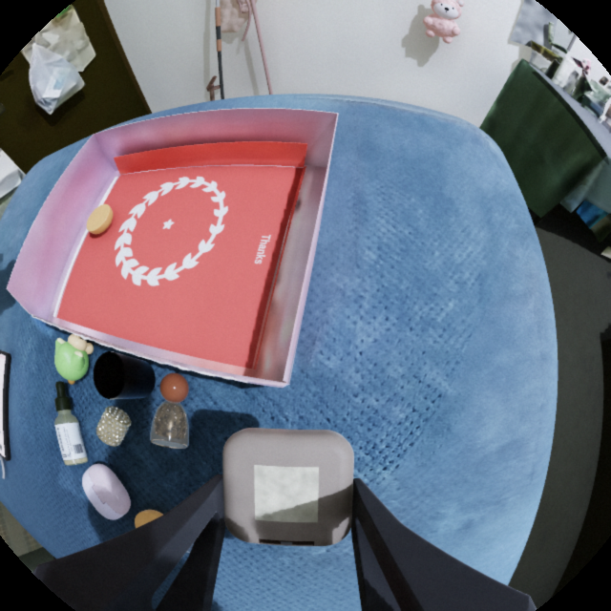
Question: Should the end effector go left or right so it's aligned with the speckled glass container at (169, 432)?
Answer: left

Question: Tell me how to nudge the arm so it's aiming right at the pink tray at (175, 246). (Unit: centimeters)
Answer: 11.9 left, then 9.6 up

Question: From the wrist camera view, how far is the green toy from the fingertips, in centimeters? Leave out the unit.
Answer: 22.6

Question: the small glass bottle at (70, 426) or the black cup closer to fingers
Answer: black cup

Question: What lateral offset separates the white earbud case at (108, 485) from the gripper's fingertips, in centimeters?
Answer: 16.3 left

Question: how far in front of the tool tip is the white earbud case at (108, 485), along the approach
(Unit: centimeters) Leave out the unit.
Answer: 4.3

